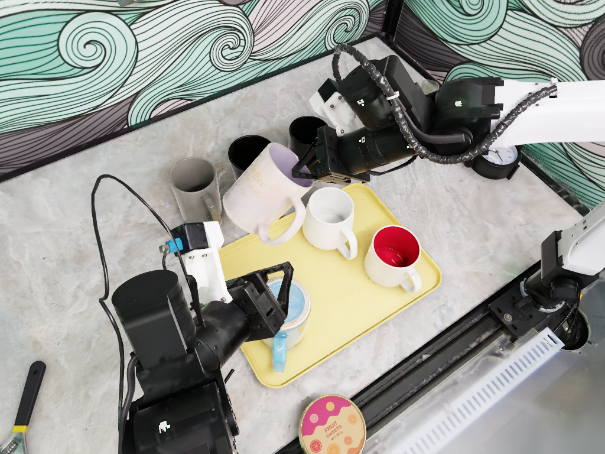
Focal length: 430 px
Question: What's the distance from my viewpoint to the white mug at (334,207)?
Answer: 83.0 cm

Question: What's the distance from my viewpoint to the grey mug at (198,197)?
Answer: 73.4 cm

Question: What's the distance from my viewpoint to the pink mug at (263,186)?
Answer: 58.9 cm

